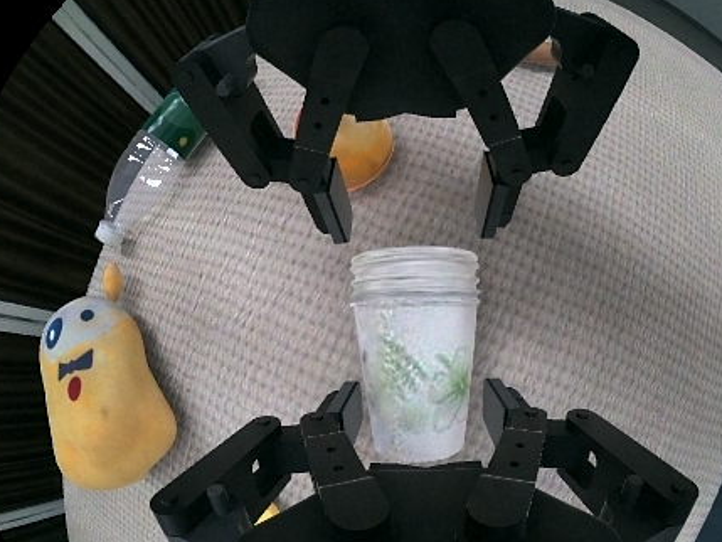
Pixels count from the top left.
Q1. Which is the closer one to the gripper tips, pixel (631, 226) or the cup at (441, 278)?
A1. The cup at (441, 278)

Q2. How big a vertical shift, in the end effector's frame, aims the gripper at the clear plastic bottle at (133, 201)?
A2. 13.1 cm up

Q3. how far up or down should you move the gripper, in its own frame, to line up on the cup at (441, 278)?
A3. 5.7 cm up

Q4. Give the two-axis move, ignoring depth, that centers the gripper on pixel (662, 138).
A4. 26.0 cm right, then 21.2 cm up

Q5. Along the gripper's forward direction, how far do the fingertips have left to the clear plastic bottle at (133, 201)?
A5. 5.9 cm

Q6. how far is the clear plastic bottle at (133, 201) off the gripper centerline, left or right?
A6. 24.7 cm left

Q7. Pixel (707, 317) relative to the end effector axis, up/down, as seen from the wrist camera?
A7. 2.9 cm up

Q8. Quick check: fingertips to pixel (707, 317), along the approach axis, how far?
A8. 6.6 cm

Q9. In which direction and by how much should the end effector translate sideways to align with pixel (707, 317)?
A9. 26.7 cm right

